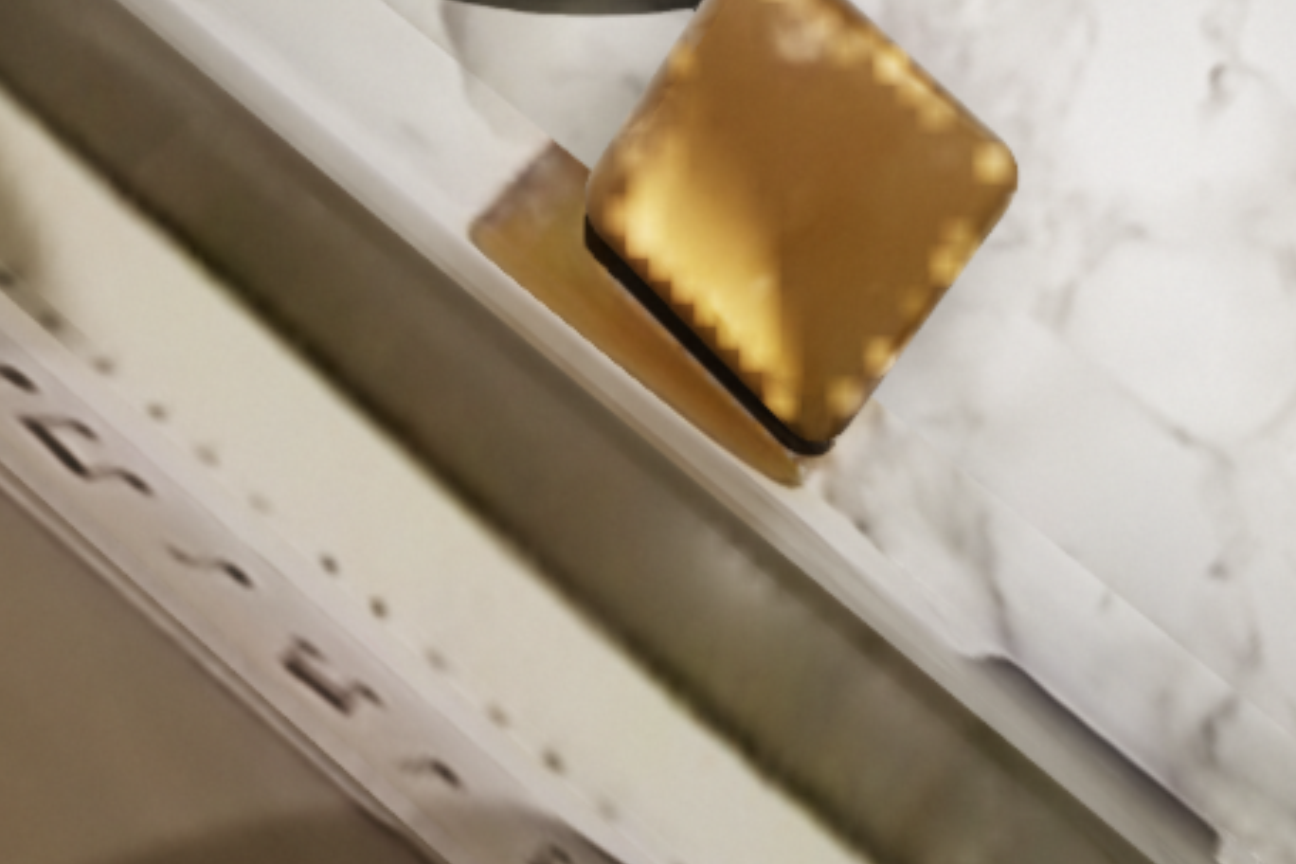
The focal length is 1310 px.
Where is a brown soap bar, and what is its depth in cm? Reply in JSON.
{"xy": [859, 189], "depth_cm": 14.9}
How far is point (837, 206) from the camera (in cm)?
14.9
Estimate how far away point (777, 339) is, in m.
0.148
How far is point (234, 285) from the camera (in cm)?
11.2
